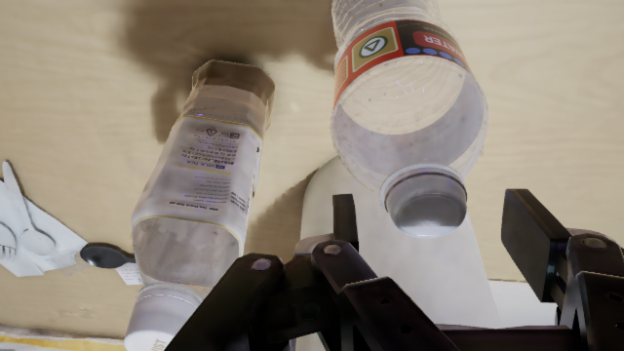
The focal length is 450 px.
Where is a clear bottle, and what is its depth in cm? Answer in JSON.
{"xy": [405, 112], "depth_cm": 17.0}
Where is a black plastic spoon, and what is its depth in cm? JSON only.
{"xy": [111, 259], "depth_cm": 50.7}
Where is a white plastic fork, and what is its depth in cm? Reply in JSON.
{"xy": [10, 239], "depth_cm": 48.5}
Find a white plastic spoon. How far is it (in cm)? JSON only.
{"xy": [42, 241], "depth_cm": 48.9}
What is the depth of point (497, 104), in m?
0.363
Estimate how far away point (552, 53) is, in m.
0.332
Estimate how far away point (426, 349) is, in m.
0.079
